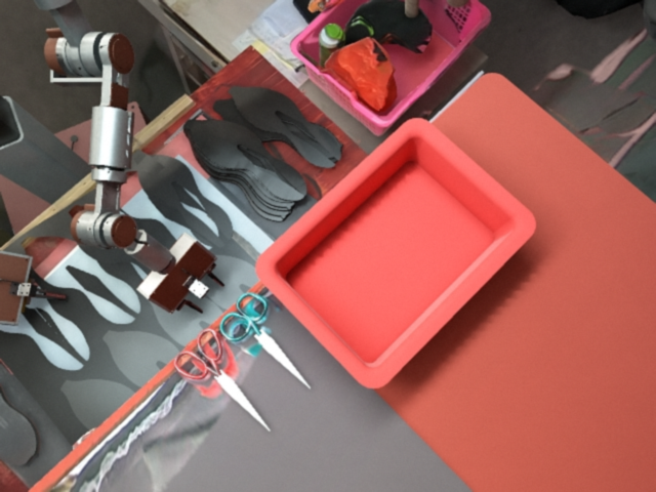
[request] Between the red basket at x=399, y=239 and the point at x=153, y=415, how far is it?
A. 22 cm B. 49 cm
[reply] B
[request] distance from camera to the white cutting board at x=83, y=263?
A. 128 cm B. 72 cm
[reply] A
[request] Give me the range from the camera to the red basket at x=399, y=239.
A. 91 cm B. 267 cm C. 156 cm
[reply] A
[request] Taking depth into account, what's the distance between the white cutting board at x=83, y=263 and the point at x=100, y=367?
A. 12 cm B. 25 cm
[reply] B
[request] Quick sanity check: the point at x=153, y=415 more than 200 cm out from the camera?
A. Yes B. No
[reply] B
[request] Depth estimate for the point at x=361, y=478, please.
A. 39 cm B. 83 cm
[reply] B
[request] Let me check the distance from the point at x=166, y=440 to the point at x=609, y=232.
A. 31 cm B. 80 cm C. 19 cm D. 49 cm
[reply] B
